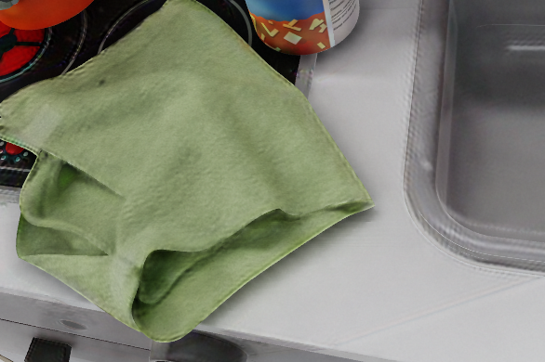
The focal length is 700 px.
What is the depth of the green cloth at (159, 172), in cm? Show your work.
True span ≈ 15.5 cm
Edges: (28, 262), (290, 83)
Span in pixels = √((290 - 28)² + (262 - 83)²) = 317 px
Distance = focal length · true span / span in pixels = 700 · 15.5 / 317 = 34.2 cm
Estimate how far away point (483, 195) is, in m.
0.350
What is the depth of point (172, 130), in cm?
34.2
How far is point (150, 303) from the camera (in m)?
0.314
